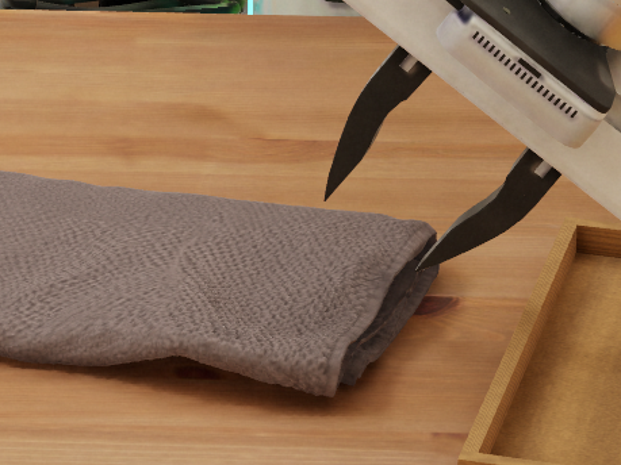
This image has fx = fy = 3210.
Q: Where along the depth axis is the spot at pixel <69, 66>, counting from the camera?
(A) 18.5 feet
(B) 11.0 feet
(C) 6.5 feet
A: C
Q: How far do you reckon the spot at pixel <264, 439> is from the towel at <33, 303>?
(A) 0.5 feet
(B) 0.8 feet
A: A
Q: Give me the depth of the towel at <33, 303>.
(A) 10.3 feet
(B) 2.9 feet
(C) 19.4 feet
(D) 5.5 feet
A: D
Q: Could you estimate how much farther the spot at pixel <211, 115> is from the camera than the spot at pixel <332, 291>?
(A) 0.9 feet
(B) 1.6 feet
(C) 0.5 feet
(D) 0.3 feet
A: A
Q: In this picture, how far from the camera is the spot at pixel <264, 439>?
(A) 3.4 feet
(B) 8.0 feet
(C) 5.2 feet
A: C
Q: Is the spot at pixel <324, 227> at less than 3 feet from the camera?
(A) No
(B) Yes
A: A
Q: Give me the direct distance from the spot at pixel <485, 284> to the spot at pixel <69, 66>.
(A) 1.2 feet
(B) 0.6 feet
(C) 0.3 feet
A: A
